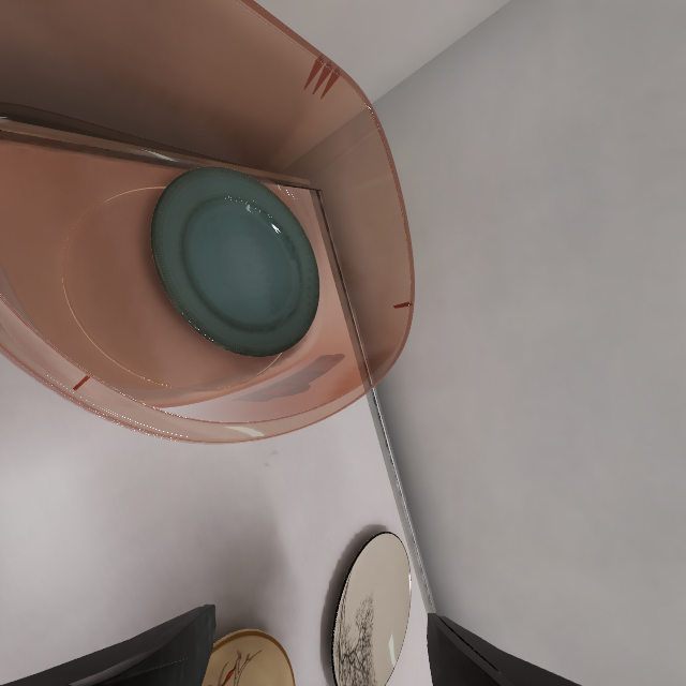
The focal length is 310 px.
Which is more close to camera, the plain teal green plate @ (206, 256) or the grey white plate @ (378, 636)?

It looks like the plain teal green plate is nearer.

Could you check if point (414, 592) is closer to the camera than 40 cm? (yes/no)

no

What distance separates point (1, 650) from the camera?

The depth is 21.1 cm.

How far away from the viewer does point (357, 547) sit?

Maybe 49.8 cm.

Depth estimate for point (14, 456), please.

I'd estimate 22.6 cm.

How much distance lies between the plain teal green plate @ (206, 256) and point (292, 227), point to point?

Roughly 14.2 cm.

